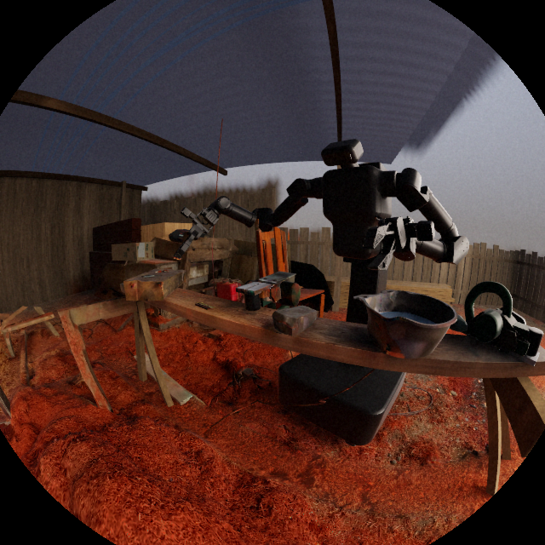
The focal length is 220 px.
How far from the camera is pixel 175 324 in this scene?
6.786ft

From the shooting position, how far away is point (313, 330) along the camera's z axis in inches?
21.56

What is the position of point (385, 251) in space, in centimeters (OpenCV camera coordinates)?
(27.4, -5.1, 47.6)

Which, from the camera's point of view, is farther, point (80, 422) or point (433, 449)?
point (433, 449)

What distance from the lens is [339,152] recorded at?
674mm

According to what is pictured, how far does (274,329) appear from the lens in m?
0.56

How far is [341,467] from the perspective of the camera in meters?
0.66

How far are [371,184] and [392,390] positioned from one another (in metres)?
0.87

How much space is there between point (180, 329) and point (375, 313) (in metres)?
2.10

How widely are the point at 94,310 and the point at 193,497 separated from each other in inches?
35.88

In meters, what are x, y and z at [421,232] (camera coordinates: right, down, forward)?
(0.401, -0.109, 0.483)

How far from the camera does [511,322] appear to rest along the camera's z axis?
29.7cm

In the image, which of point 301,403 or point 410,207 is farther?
point 301,403

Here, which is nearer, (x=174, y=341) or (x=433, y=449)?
(x=433, y=449)

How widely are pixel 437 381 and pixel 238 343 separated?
1664 mm

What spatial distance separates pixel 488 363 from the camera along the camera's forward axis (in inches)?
11.20

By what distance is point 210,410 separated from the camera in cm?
103.5
